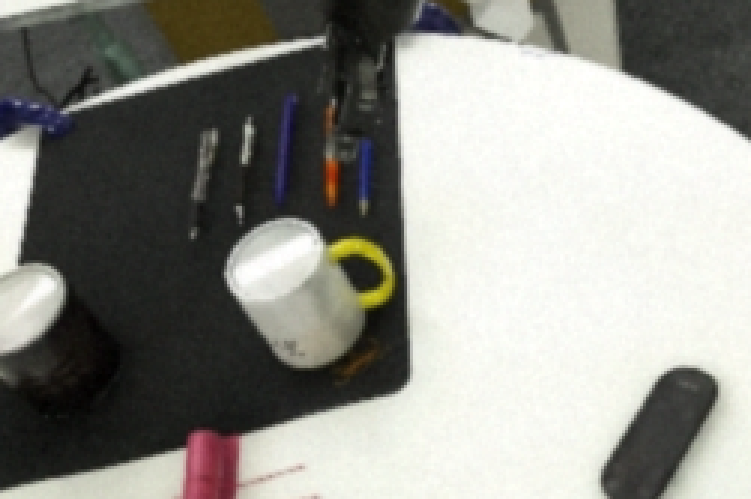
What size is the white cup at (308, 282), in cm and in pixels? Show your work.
Real size ≈ 11.7 cm
Endpoints: (256, 230), (358, 332)
Apparent size = sqrt((358 - 256)^2 + (332 - 230)^2) = 144 px
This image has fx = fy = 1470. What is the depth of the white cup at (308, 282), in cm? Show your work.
Depth = focal length * real size / apparent size = 1470 * 11.7 / 144 = 119.4 cm
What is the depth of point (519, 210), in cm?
125.5
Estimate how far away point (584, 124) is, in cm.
130.3
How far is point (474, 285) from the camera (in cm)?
121.3
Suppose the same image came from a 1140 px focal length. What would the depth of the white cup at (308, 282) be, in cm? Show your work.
Depth = focal length * real size / apparent size = 1140 * 11.7 / 144 = 92.6 cm
